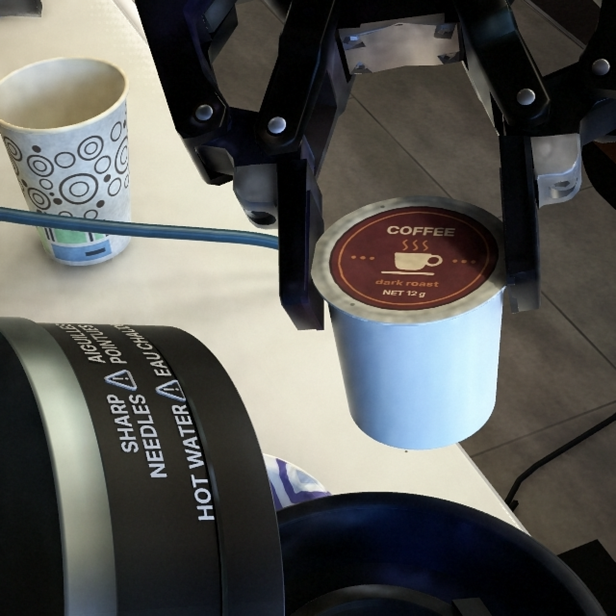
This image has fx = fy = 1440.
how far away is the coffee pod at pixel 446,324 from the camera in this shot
328 mm
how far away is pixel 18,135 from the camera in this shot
872 mm
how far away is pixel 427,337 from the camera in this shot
329 mm
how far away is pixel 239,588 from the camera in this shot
236 mm
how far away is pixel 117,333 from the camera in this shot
268 mm
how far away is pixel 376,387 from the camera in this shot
344 mm
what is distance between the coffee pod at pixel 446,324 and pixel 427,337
5 mm
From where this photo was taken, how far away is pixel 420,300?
329 mm
